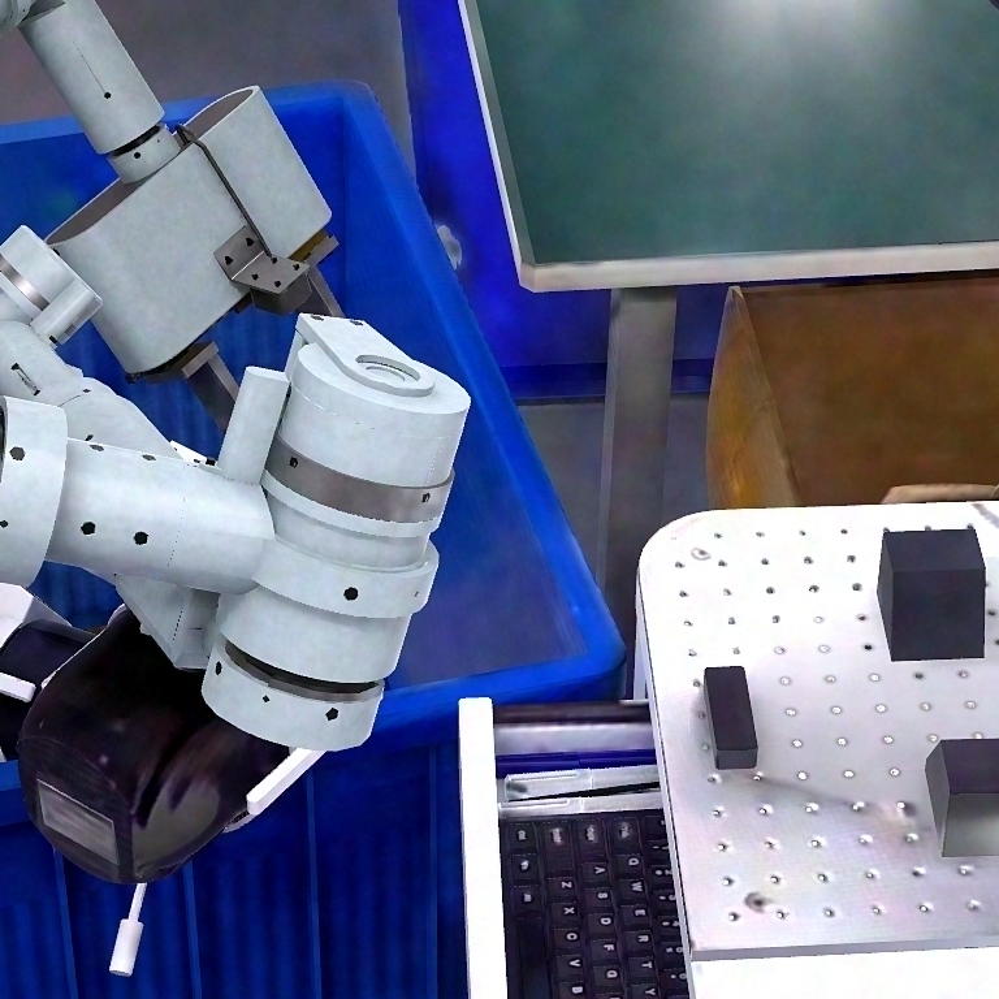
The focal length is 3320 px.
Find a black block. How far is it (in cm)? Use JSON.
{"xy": [912, 589], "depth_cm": 182.9}
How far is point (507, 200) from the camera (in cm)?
218.7
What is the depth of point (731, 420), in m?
2.223
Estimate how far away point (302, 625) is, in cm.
119.9
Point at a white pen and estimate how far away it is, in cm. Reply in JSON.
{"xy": [533, 788], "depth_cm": 185.0}
